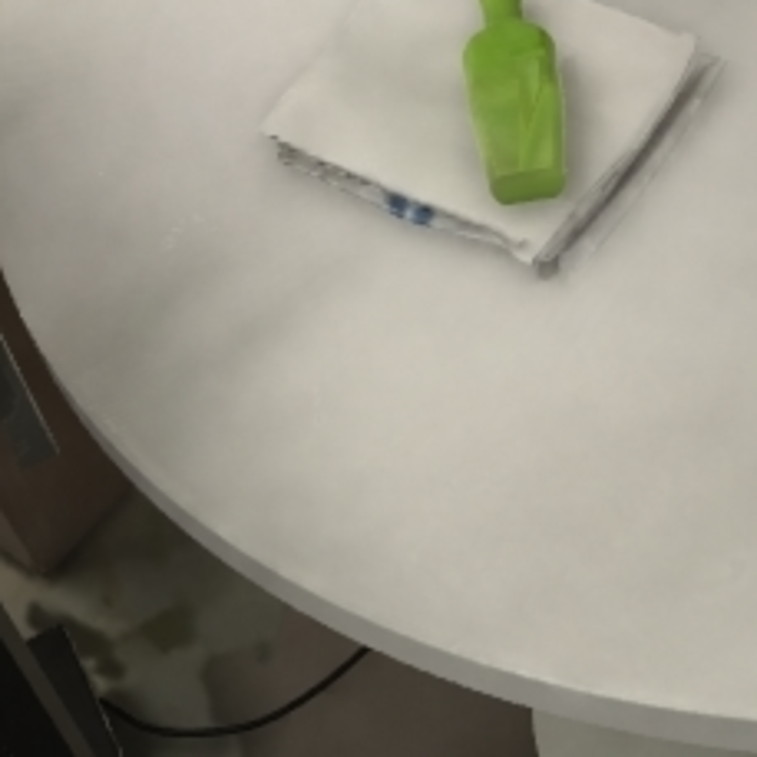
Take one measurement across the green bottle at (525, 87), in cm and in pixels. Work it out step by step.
True size ≈ 4.3 cm
Opposite edges: (466, 96), (561, 82)
Size in the image = √((561 - 466)² + (96 - 82)²) = 96 px
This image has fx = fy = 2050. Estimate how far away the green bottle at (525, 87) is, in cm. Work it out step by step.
Distance from the camera = focal length × true size / size in the image = 2050 × 4.3 / 96 = 91.8 cm
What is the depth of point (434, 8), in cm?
99.7
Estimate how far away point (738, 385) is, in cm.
83.6
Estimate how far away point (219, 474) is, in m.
0.870
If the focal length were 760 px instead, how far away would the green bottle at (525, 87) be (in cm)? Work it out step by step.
Distance from the camera = focal length × true size / size in the image = 760 × 4.3 / 96 = 34.0 cm
